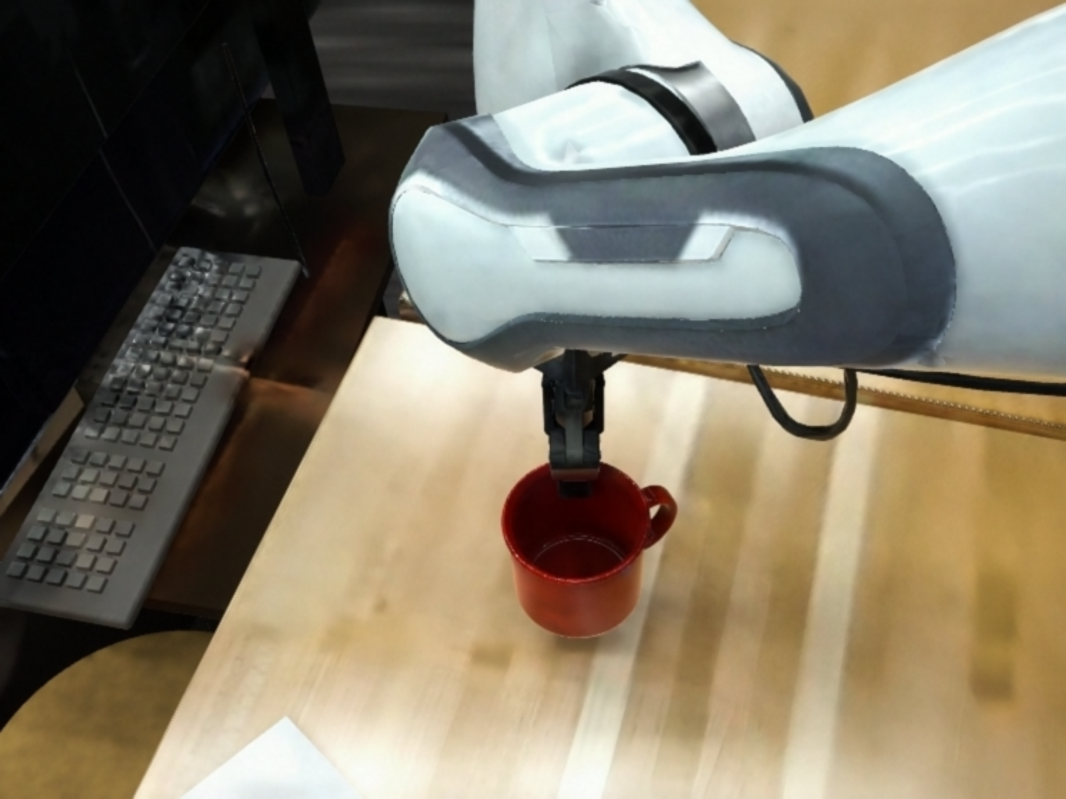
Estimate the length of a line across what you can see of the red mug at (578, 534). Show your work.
Physical size ≈ 11.0 cm
Edge pixels: (538, 625), (610, 465)
Apparent size = √((610 − 538)² + (625 − 465)²) = 175 px
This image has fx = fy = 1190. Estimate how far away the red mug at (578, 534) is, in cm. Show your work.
Depth = focal length × physical size / apparent size = 1190 × 11.0 / 175 = 74.8 cm
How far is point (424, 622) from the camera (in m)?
0.805
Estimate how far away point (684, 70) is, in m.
0.469
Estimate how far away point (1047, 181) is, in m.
0.275
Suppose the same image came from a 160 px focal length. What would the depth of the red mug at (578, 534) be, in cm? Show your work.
Depth = focal length × physical size / apparent size = 160 × 11.0 / 175 = 10.1 cm
